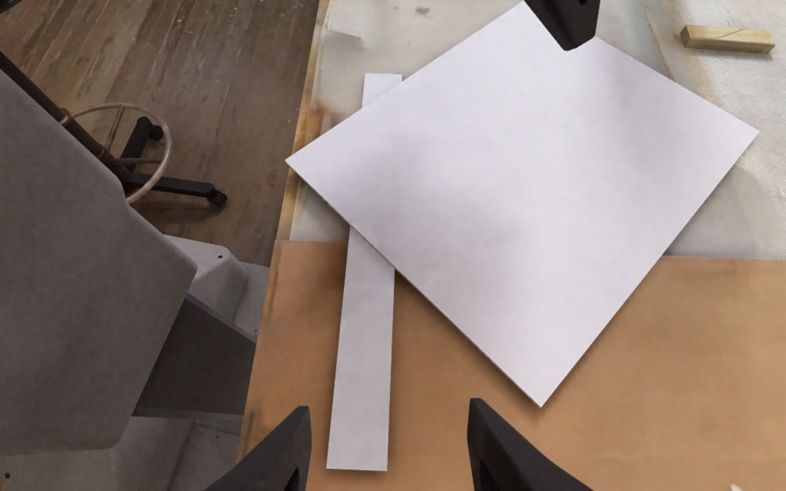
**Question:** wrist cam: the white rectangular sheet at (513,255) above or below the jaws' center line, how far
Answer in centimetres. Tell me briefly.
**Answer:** The white rectangular sheet is 1.3 cm up.

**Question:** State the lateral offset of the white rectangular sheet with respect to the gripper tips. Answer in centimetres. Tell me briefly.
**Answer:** 6.1 cm right or so.

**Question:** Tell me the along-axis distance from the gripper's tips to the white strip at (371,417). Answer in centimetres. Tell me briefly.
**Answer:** It's 4.2 cm.

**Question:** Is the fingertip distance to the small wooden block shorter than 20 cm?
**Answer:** no

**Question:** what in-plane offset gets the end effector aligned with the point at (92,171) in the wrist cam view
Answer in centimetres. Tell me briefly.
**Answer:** It needs 18.3 cm left and 4.5 cm up.

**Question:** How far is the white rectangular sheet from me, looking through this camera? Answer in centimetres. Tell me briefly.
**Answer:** The camera is 19.1 cm from the white rectangular sheet.

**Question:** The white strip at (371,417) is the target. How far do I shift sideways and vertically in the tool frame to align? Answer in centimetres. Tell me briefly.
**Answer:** Move the gripper 0.8 cm left and 3.8 cm down.

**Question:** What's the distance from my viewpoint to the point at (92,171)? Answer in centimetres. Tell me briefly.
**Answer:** I'd estimate 23.8 cm.

